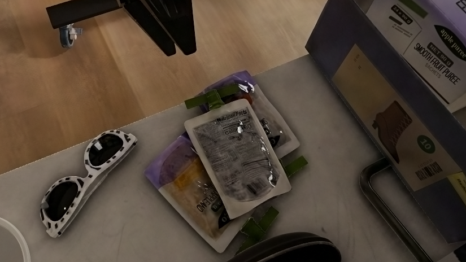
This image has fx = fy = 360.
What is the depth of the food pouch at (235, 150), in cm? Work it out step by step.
Real size ~ 13.0 cm
Edge pixels: (206, 92), (262, 204)
Apparent size = sqrt((262 - 206)**2 + (204 - 92)**2) = 125 px
Distance = focal length * real size / apparent size = 360 * 13.0 / 125 = 37.4 cm
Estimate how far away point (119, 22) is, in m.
1.187
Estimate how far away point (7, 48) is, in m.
1.116
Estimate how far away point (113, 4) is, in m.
1.100
